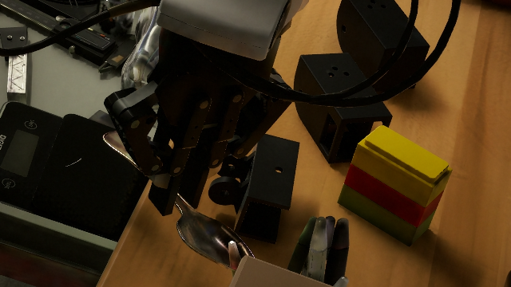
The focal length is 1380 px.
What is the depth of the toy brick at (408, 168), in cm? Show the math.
True size ≈ 6.9 cm
Endpoints: (361, 140), (443, 189)
Size in pixels = √((443 - 361)² + (189 - 140)²) = 96 px
Depth = focal length × true size / size in pixels = 1380 × 6.9 / 96 = 99.2 cm
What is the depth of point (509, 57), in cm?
124.4
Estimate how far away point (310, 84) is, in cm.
107.5
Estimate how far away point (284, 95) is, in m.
0.797
